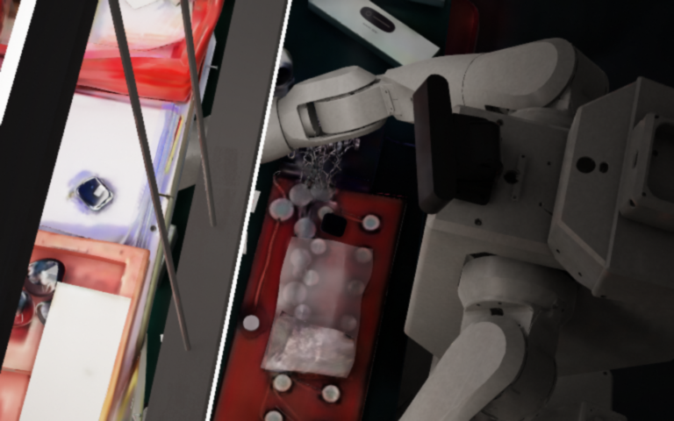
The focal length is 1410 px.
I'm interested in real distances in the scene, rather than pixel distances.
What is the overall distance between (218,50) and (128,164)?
84.1 cm

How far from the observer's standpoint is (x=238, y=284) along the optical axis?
103.69 inches

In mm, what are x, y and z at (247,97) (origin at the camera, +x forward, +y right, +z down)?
(1410, -90, -112)

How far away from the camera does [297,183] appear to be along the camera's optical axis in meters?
2.689

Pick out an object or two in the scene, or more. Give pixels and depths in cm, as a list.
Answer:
- round disc (302,196): 267.2 cm
- red tray (105,276): 195.4 cm
- white card (67,387): 186.8 cm

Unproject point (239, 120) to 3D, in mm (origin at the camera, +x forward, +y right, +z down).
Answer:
(1399, -97, -89)

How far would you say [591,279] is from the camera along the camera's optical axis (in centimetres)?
173.9

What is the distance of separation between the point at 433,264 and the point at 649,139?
357 millimetres

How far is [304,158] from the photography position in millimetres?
2636

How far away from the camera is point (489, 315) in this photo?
185.4 centimetres

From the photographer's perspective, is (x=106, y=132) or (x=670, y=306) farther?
(x=106, y=132)

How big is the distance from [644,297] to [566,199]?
15.4cm

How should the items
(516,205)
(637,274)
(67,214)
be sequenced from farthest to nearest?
(67,214) > (516,205) > (637,274)

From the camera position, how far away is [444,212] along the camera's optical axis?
179.8 centimetres

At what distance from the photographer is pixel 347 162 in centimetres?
266.0

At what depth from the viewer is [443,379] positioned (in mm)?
1820

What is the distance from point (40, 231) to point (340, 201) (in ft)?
2.711

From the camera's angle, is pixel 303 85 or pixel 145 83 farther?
pixel 303 85
